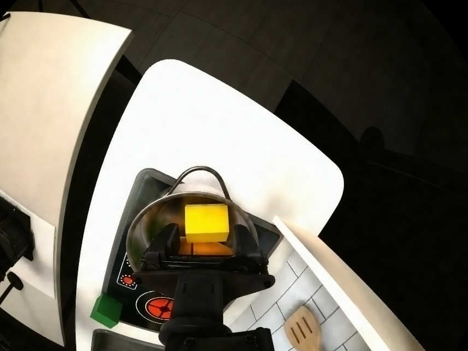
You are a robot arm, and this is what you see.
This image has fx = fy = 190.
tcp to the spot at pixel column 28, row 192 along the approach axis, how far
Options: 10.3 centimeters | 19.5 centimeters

10.3 centimeters

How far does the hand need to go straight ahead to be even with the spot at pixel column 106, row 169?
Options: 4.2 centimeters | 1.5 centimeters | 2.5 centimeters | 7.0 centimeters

2.5 centimeters

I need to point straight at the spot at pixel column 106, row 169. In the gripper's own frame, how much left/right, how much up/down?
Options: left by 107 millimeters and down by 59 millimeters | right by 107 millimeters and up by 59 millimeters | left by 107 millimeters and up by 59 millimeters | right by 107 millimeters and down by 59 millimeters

left by 107 millimeters and up by 59 millimeters

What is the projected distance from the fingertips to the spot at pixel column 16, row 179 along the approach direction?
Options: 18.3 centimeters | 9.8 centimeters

9.8 centimeters

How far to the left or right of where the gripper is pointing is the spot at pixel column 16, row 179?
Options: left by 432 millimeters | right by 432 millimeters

left by 432 millimeters

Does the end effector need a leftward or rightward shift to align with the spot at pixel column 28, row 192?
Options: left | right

left

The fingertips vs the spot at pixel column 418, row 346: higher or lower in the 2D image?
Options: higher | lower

higher

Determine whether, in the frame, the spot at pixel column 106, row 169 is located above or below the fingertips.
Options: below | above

above

